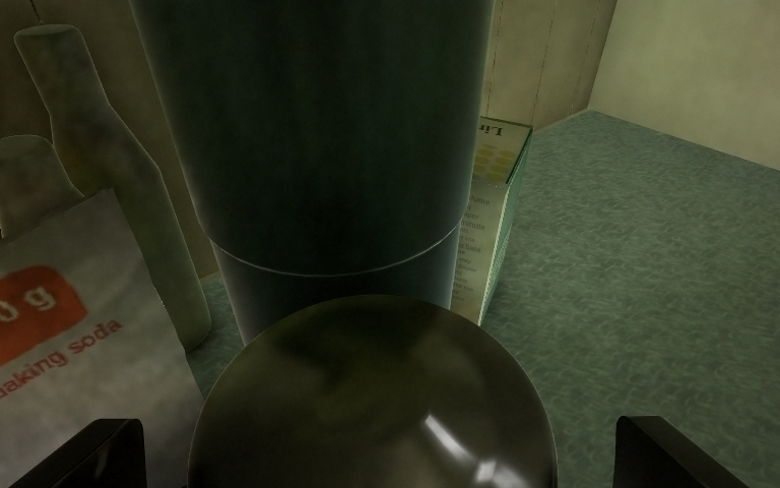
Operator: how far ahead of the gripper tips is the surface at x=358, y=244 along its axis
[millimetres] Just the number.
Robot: 24
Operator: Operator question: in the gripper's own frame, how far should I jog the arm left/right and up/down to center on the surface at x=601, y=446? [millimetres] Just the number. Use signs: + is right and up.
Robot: 104, -74
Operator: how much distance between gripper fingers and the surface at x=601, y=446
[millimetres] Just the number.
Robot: 176
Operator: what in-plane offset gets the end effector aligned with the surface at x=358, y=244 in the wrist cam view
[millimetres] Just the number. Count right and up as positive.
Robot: -6, 36
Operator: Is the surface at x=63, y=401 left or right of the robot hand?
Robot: left
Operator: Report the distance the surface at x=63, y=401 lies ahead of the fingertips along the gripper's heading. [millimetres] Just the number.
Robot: 55
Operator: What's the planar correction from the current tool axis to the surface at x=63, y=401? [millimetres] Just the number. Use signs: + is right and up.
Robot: -104, -19
